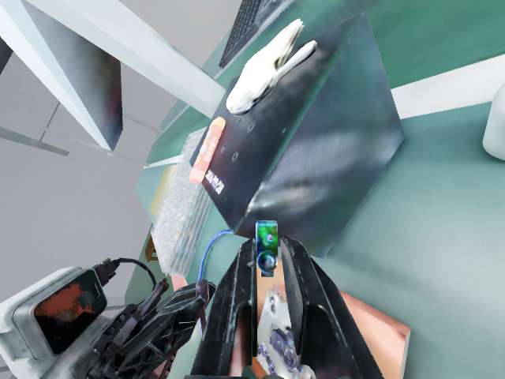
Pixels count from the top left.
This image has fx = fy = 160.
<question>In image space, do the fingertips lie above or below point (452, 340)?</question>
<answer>The fingertips appear above point (452, 340) in the frame.</answer>
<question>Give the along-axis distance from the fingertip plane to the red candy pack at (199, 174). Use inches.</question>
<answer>I'd say 3.1 inches.</answer>
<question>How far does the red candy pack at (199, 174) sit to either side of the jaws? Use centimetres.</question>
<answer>6.8 centimetres left, more or less.</answer>
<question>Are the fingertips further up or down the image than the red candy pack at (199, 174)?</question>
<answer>In the image, the fingertips appear further down.</answer>
